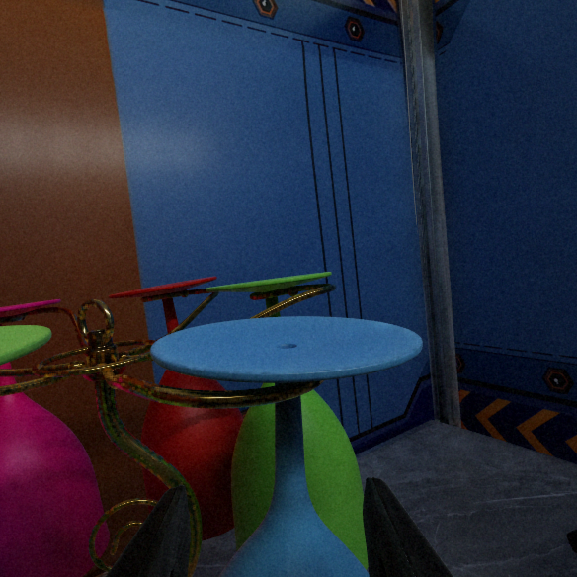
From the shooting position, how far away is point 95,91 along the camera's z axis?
1.677 feet

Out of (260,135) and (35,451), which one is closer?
(35,451)

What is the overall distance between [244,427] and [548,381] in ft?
2.197

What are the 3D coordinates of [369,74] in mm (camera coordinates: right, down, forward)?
(158, -419, 766)

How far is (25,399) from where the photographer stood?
244 millimetres

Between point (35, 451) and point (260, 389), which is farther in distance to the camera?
point (35, 451)

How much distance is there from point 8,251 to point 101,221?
110 mm

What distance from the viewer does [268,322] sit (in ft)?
0.466

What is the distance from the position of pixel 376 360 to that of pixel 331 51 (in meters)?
0.780

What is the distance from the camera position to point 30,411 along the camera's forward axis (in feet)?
0.788

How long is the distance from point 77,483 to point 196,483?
7.2 centimetres

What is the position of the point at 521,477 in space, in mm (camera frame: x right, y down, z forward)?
(345, 281, 583)

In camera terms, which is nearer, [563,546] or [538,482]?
[563,546]

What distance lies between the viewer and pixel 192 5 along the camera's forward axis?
0.580 metres

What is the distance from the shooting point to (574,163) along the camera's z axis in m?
0.613

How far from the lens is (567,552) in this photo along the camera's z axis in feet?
1.432

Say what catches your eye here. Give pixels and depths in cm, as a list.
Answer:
- wine glass rack (97, 368): 15.9 cm

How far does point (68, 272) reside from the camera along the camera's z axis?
1.617 ft
